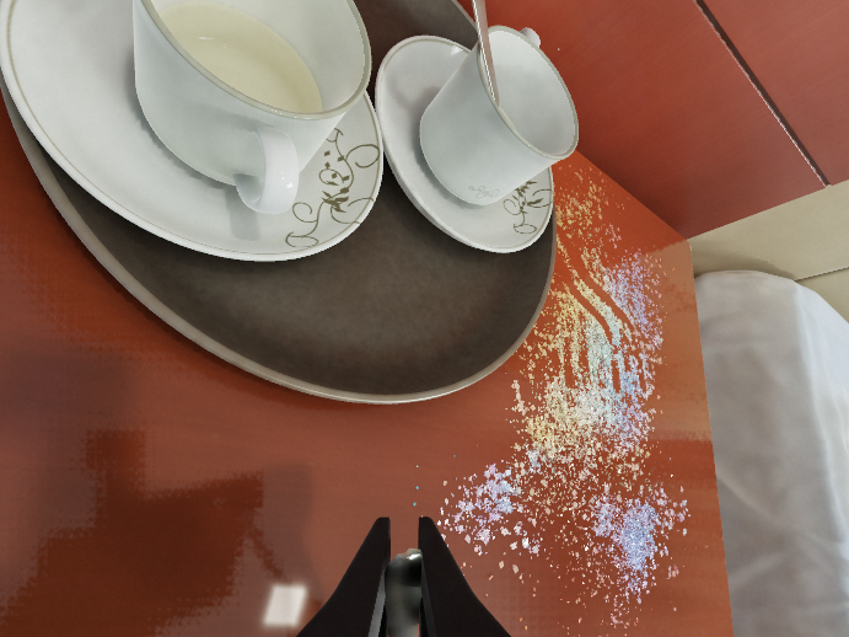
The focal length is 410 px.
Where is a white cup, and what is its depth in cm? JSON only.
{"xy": [477, 128], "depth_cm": 19.7}
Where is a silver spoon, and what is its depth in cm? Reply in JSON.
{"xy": [397, 587], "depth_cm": 8.2}
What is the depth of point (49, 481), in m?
0.129
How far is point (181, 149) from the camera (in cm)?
14.8
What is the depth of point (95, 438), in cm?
13.7
